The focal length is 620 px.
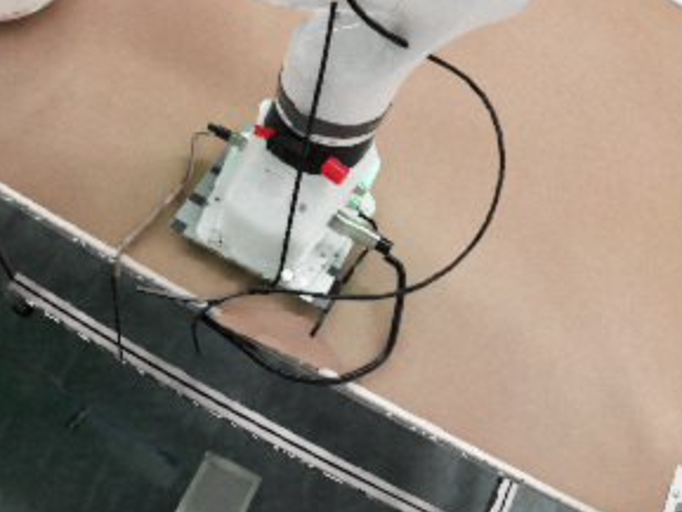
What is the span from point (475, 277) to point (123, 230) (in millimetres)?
424

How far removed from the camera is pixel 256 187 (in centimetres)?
62.1

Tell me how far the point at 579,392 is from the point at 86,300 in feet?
3.688

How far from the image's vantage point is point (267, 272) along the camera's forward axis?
66.1 cm

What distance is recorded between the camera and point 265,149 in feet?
2.036

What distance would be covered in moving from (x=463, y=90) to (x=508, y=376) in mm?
435

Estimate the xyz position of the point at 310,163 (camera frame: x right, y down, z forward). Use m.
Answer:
(-0.031, -0.091, 0.612)

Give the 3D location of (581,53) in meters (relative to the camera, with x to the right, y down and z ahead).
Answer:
(0.426, -0.377, 1.028)

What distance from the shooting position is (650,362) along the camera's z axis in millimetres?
771

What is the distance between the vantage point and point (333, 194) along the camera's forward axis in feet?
2.075

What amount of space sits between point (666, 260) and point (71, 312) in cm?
110.5

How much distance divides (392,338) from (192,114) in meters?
0.378

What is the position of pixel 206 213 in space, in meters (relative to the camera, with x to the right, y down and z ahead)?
(-0.148, -0.048, 0.676)

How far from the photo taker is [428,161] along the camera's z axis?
32.28 inches

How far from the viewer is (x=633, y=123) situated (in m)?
0.980

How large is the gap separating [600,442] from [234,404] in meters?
0.729

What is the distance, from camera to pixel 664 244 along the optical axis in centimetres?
87.5

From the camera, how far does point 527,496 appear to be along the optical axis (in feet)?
4.682
